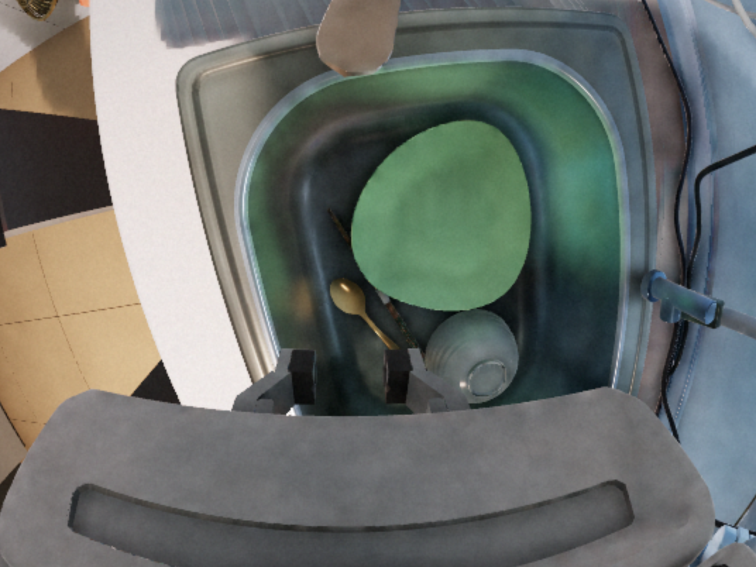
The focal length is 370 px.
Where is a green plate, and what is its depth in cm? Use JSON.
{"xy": [435, 185], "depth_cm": 42.8}
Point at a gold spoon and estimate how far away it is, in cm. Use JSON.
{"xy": [347, 298], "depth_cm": 46.9}
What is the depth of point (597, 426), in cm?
8.2
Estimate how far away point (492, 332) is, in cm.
42.8
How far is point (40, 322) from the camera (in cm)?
121.6
